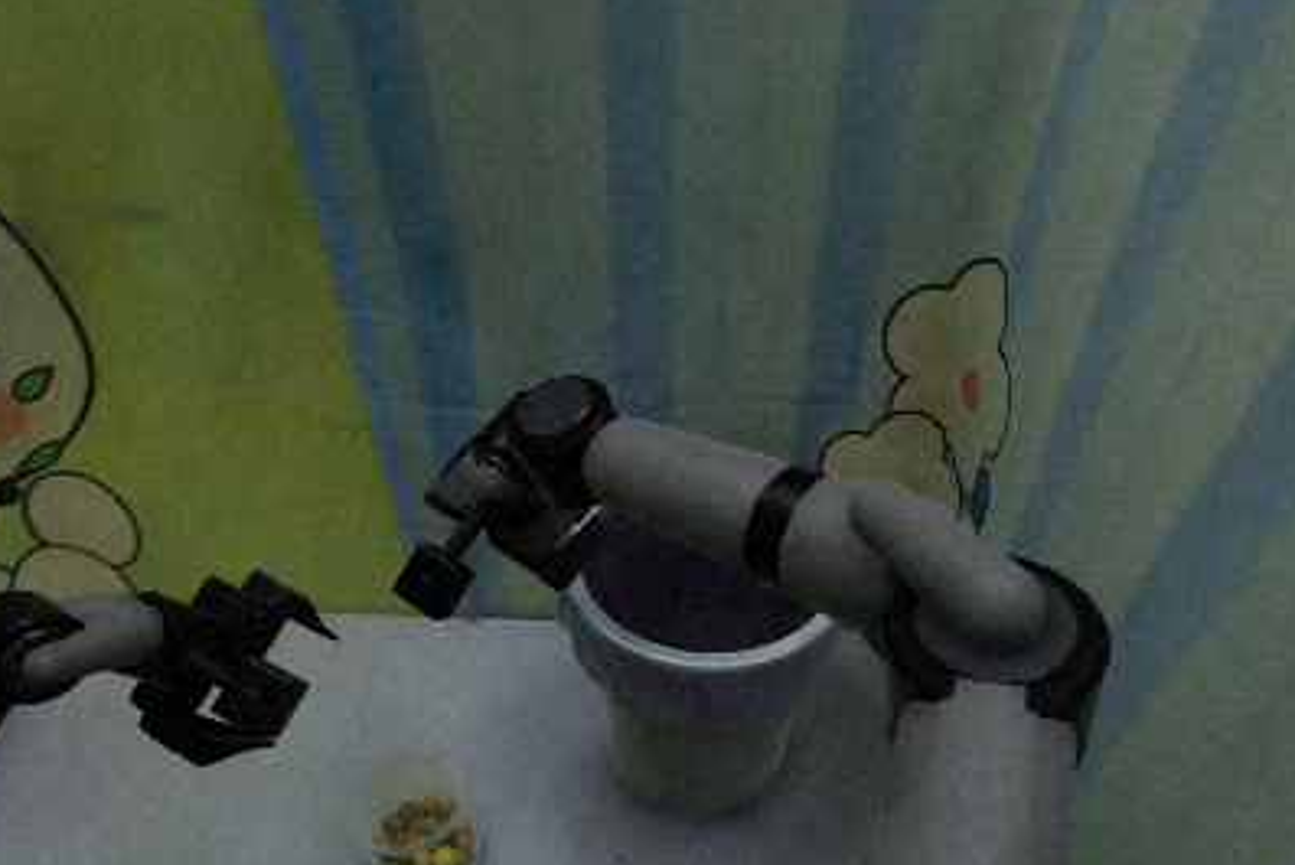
Does a 20 centimetres opening suffice to grasp the clear plastic container across its width?
Answer:
Yes
